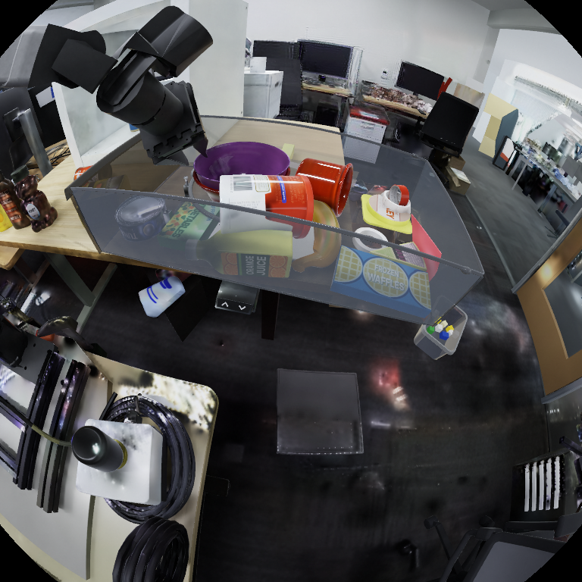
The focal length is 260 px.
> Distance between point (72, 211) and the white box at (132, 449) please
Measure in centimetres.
49.6 cm
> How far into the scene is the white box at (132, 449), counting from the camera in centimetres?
16.8 cm
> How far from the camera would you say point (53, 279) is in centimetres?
124.0 cm
